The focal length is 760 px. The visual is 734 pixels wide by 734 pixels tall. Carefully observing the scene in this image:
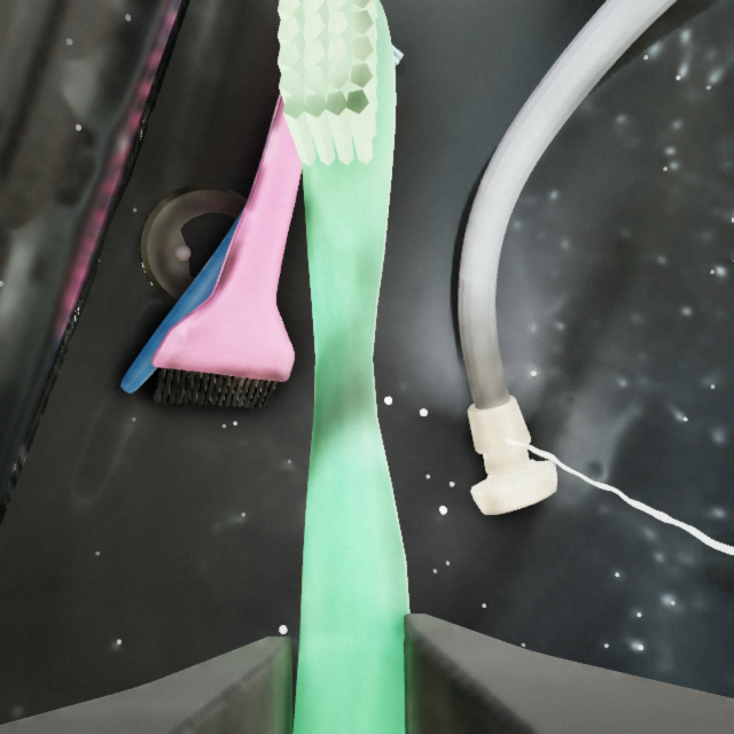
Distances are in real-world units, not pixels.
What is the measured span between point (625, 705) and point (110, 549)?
31.2 cm

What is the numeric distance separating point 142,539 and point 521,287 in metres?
0.203

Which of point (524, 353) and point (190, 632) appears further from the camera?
point (524, 353)

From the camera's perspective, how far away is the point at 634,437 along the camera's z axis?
13.83 inches

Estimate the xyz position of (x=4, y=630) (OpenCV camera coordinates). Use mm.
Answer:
(-137, 100, 289)

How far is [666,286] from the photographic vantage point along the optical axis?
13.55 inches

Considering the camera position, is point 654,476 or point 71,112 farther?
point 654,476

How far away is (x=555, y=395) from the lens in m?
0.361

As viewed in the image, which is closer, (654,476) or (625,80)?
(625,80)

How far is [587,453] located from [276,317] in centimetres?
15.7

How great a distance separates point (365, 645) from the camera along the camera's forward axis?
0.268 ft

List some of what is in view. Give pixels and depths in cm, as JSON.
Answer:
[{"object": "blue toothbrush", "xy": [203, 293], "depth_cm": 31.5}, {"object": "pink dye brush", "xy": [256, 341], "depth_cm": 32.8}, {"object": "grey hose", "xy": [492, 213], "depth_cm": 30.2}, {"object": "green brush", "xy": [356, 51], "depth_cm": 8.3}]

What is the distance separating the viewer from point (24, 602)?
0.971ft

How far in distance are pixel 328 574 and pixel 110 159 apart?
0.177 meters

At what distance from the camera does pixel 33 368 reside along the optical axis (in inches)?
8.88

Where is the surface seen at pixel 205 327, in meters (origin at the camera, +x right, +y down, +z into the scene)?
(-0.067, -0.016, 0.316)

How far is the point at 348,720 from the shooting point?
0.262 ft

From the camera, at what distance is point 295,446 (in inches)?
13.92
